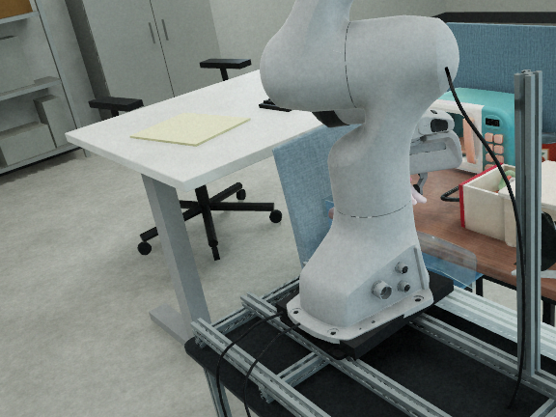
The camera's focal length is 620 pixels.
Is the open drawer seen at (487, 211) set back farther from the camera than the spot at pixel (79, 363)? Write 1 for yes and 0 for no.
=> 0
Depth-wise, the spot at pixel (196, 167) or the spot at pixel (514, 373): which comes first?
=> The spot at pixel (514, 373)
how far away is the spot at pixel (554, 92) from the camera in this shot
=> 3.9 feet
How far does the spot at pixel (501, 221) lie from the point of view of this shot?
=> 3.3 feet
